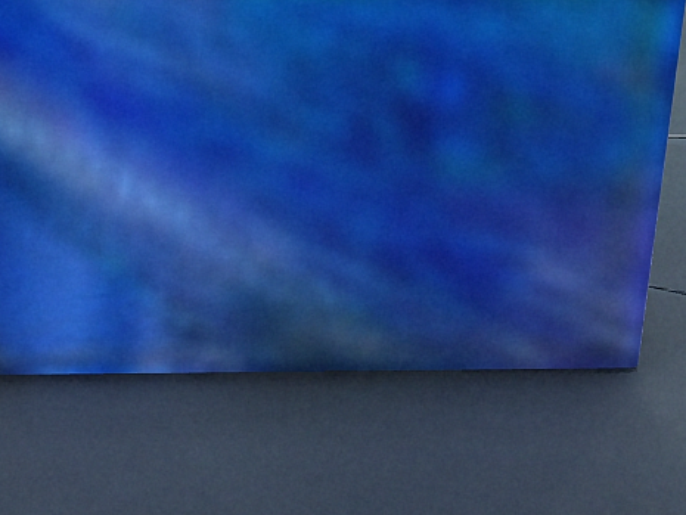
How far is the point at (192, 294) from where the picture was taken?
41.9 cm
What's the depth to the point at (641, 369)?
44.3 cm
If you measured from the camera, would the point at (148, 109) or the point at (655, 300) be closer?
the point at (148, 109)
